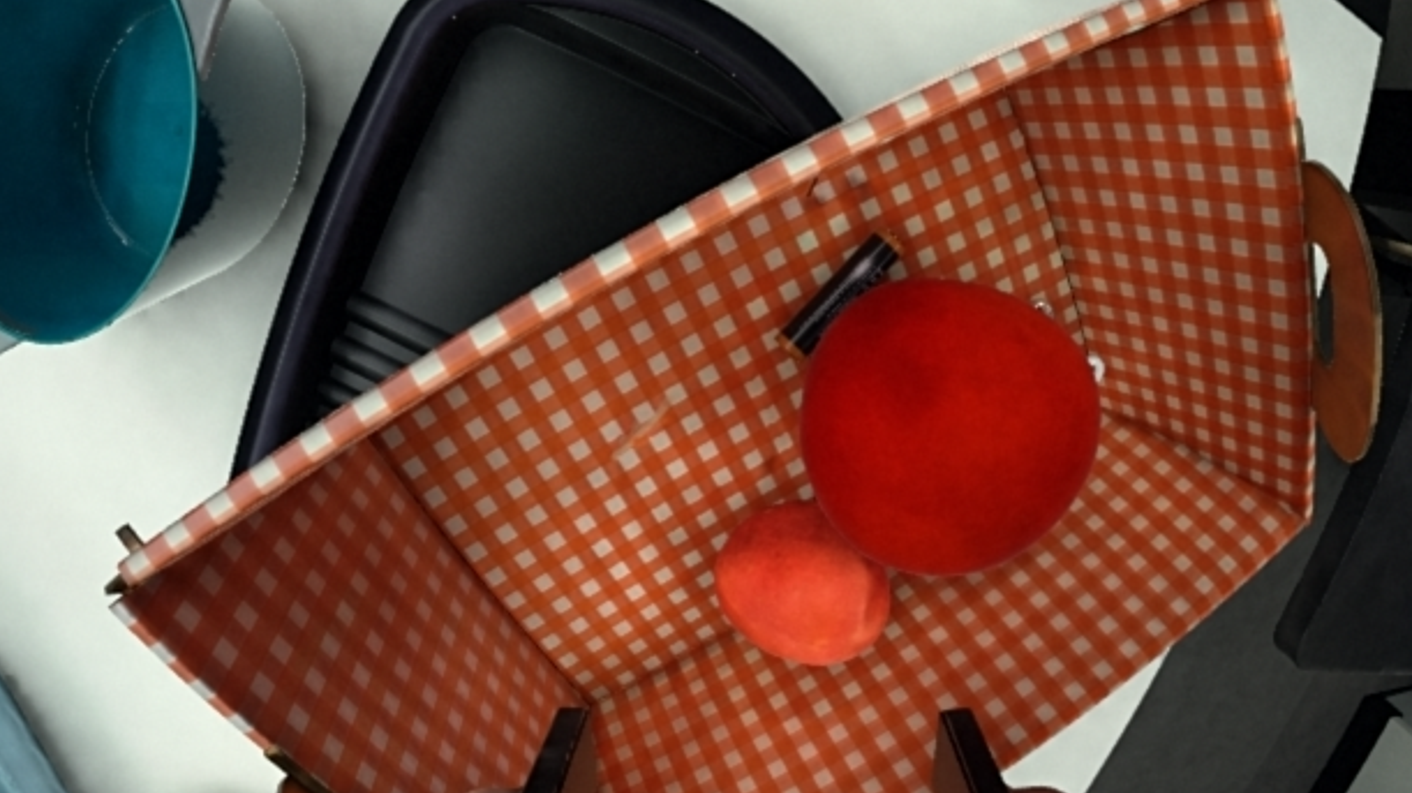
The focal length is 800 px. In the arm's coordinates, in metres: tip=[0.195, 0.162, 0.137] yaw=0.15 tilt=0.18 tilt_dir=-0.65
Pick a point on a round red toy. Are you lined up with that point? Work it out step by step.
Round red toy: at (821, 590)
Going straight down, the gripper lands at: (735, 585)
Gap right in the picture: about 0.021 m
Gap up in the picture: about 0.007 m
Picture right, in the arm's axes = (cos(yaw), sin(yaw)) = (cos(0.15), sin(0.15)) = (0.989, 0.149)
Picture up, in the arm's axes = (-sin(yaw), cos(yaw)) = (-0.149, 0.989)
Move = gap right * picture right + gap up * picture up = 0.021 * (0.989, 0.149) + 0.007 * (-0.149, 0.989) = (0.020, 0.010) m
New position = tip + move = (0.195, 0.162) + (0.020, 0.010) = (0.215, 0.172) m
Distance to move = sqrt(0.020^2 + 0.010^2) = 0.022 m
Lined up (within 0.02 m)? 0.022 >= 0.02, so no
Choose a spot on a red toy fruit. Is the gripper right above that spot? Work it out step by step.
Red toy fruit: at (962, 484)
Going straight down, the gripper lands at: (735, 585)
Gap right in the picture: about 0.044 m
Gap up in the picture: about 0.052 m
Picture right, in the arm's axes = (cos(yaw), sin(yaw)) = (cos(0.15), sin(0.15)) = (0.989, 0.149)
Picture up, in the arm's axes = (-sin(yaw), cos(yaw)) = (-0.149, 0.989)
Move = gap right * picture right + gap up * picture up = 0.044 * (0.989, 0.149) + 0.052 * (-0.149, 0.989) = (0.036, 0.058) m
New position = tip + move = (0.195, 0.162) + (0.036, 0.058) = (0.231, 0.220) m
Distance to move = sqrt(0.036^2 + 0.058^2) = 0.068 m
Lined up (within 0.02 m)? 0.068 >= 0.02, so no
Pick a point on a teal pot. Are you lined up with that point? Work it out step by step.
Teal pot: at (119, 146)
Going straight down, the gripper lands at: (735, 585)
Gap right in the picture: about -0.215 m
Gap up in the picture: about 0.140 m
Picture right, in the arm's axes = (cos(yaw), sin(yaw)) = (cos(0.15), sin(0.15)) = (0.989, 0.149)
Picture up, in the arm's axes = (-sin(yaw), cos(yaw)) = (-0.149, 0.989)
Move = gap right * picture right + gap up * picture up = -0.215 * (0.989, 0.149) + 0.140 * (-0.149, 0.989) = (-0.233, 0.106) m
New position = tip + move = (0.195, 0.162) + (-0.233, 0.106) = (-0.038, 0.268) m
Distance to move = sqrt((-0.233)^2 + 0.106^2) = 0.256 m
Lined up (within 0.02 m)? 0.256 >= 0.02, so no
